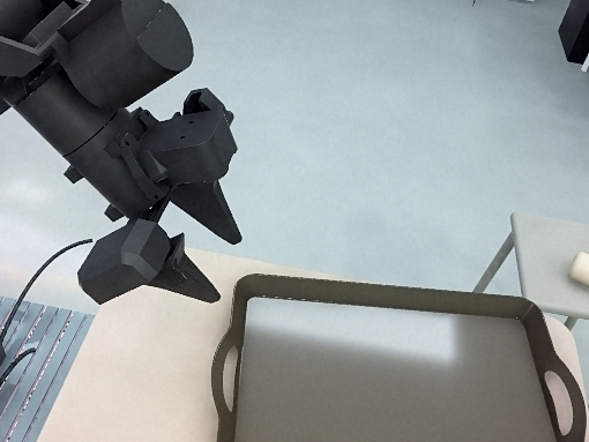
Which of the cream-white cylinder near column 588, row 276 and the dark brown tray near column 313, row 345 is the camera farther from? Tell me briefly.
Farther: the cream-white cylinder
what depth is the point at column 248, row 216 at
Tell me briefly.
7.3ft from the camera.
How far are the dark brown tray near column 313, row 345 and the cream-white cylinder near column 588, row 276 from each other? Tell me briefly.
I'd say 3.2ft.
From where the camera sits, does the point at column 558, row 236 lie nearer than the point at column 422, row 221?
yes
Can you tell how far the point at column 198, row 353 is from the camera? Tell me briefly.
Close to 2.5ft.
